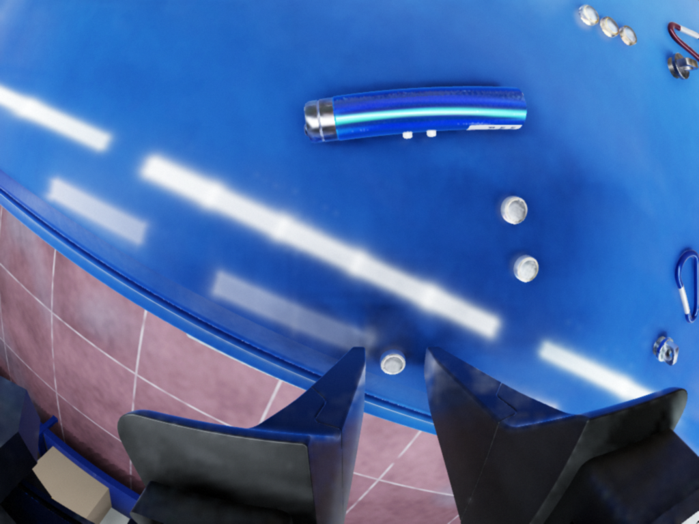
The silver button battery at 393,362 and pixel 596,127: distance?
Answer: 4.4 inches
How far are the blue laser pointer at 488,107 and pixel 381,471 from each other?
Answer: 60.1 inches
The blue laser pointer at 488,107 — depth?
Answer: 3.0 inches
